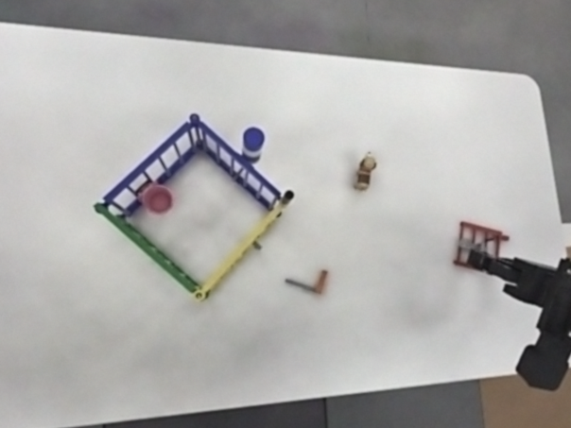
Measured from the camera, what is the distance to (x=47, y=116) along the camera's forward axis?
588 millimetres

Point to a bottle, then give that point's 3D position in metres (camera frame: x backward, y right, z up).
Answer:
(253,138), at (-0.469, -0.039, 0.096)

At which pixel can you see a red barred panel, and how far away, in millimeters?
(480, 248), 631 millimeters

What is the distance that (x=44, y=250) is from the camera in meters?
0.552

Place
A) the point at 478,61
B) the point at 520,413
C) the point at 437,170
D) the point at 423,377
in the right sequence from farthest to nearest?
the point at 478,61, the point at 520,413, the point at 437,170, the point at 423,377

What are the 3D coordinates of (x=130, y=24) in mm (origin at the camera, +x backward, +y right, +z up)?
(-1491, -604, 749)

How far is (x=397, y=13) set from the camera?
1.704 m

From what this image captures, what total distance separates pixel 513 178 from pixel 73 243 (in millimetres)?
788

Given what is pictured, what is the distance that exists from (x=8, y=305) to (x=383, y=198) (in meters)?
0.590

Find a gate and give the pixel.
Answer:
(239,250)

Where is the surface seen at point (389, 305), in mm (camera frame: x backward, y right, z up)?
(-609, 178, -158)

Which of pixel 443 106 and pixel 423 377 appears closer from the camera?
pixel 423 377

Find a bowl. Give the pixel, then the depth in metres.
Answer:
(151, 198), 0.555 metres

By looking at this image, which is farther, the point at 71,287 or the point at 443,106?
the point at 443,106

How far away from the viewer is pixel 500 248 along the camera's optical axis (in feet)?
2.168

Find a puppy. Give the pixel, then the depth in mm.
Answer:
(364, 173), 612 mm

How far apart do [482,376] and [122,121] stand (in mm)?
743

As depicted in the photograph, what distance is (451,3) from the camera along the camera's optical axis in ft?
5.801

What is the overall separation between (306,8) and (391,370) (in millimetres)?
1579

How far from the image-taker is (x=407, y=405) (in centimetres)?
135.2

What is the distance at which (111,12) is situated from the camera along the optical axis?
1.488 m

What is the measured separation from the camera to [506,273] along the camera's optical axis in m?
0.496
